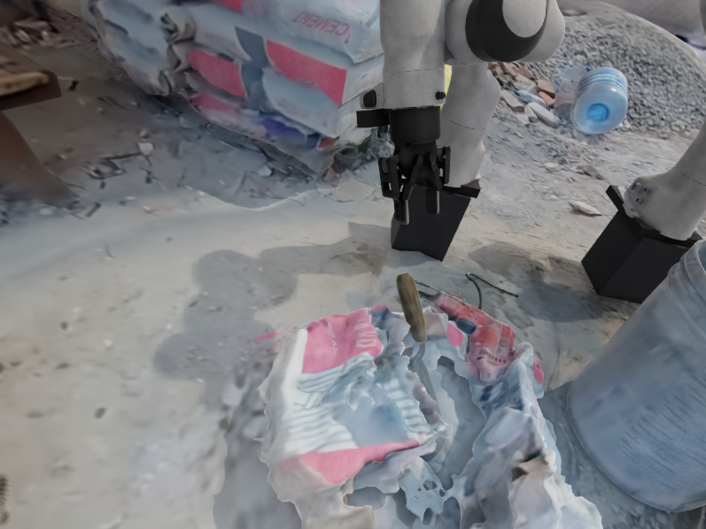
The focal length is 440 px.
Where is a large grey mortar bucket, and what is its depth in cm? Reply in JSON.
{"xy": [689, 362], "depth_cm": 60.8}
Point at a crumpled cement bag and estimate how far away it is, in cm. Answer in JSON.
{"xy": [361, 437], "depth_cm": 57.0}
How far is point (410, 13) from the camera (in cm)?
55.8
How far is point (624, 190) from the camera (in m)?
1.197
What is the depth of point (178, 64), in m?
1.405
